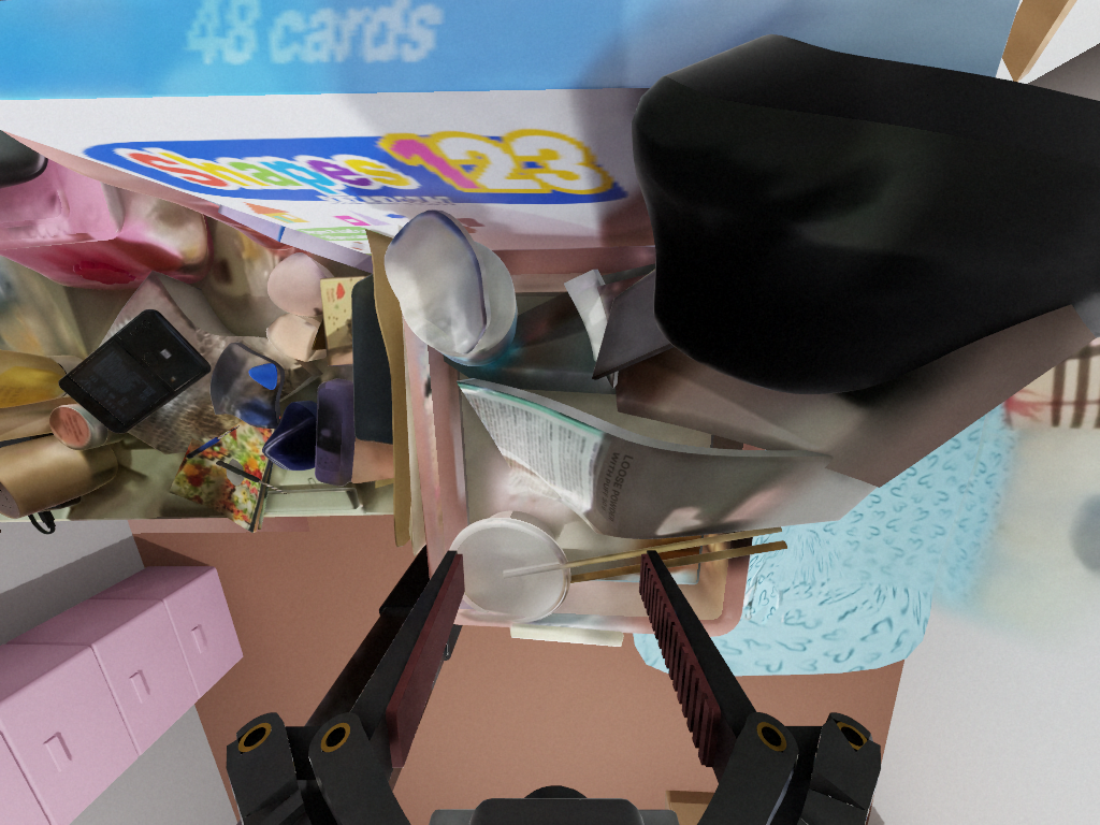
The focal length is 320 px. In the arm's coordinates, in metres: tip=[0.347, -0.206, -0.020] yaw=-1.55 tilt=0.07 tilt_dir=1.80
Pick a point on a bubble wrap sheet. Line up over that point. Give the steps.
Bubble wrap sheet: at (171, 430)
Spot straight below the gripper: (556, 498)
Offset right in the picture ≈ -0.421 m
Offset up in the picture ≈ 0.017 m
Picture right, in the arm's axes = (cos(yaw), sin(yaw)) = (cos(-1.55), sin(-1.55)) = (0.021, -1.000)
Picture up, in the arm's axes = (-sin(yaw), cos(yaw)) = (1.000, 0.021)
Move = offset right × picture right + offset up × picture up = -0.421 × (0.021, -1.000) + 0.017 × (1.000, 0.021) = (0.008, 0.421) m
Target = tip + move = (0.347, -0.206) + (0.008, 0.421) = (0.355, 0.215) m
Length of the move = √(0.008² + 0.421²) = 0.421 m
Lined up before moving (within 0.02 m)? 0.421 ≥ 0.02, so no
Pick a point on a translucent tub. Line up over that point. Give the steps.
Translucent tub: at (532, 593)
Spot straight below the gripper: (556, 498)
Offset right in the picture ≈ -0.015 m
Offset up in the picture ≈ -0.057 m
Picture right, in the arm's axes = (cos(yaw), sin(yaw)) = (cos(-1.55), sin(-1.55)) = (0.021, -1.000)
Picture up, in the arm's axes = (-sin(yaw), cos(yaw)) = (1.000, 0.021)
Move = offset right × picture right + offset up × picture up = -0.015 × (0.021, -1.000) + (-0.057) × (1.000, 0.021) = (-0.057, 0.014) m
Target = tip + move = (0.347, -0.206) + (-0.057, 0.014) = (0.290, -0.192) m
Length of the move = √((-0.057)² + 0.014²) = 0.059 m
Lined up before moving (within 0.02 m)? 0.059 ≥ 0.02, so no
